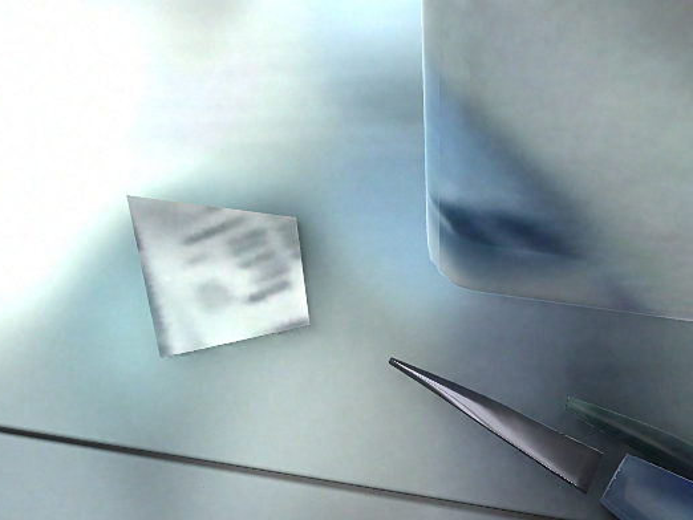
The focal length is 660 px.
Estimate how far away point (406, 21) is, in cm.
21.1
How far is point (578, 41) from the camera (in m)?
0.093
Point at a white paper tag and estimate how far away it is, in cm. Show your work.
Pixel: (251, 265)
Edge pixels: (143, 276), (299, 244)
Apparent span = sqrt((299 - 143)**2 + (276 - 244)**2) = 159 px
Physical span ~ 4.1 cm
Depth = focal length * physical span / apparent span = 660 * 4.1 / 159 = 17.0 cm
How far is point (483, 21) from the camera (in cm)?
9.3
